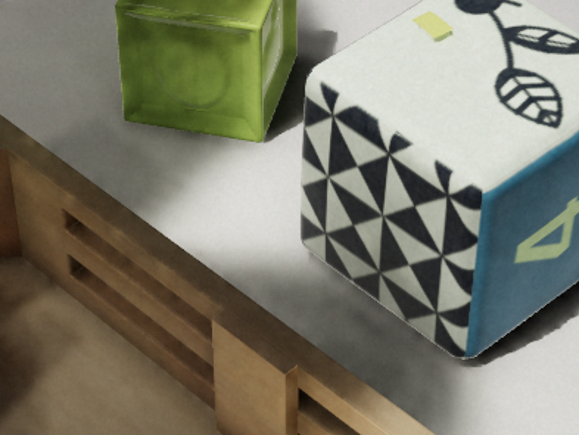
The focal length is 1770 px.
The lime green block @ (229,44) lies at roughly 62 cm from the camera.
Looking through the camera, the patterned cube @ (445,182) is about 52 cm away.
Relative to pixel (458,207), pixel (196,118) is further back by 12 cm.
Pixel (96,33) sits 69 cm from the camera.
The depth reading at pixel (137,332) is 56 cm.
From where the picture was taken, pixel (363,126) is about 54 cm away.
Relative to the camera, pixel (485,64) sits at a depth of 55 cm.
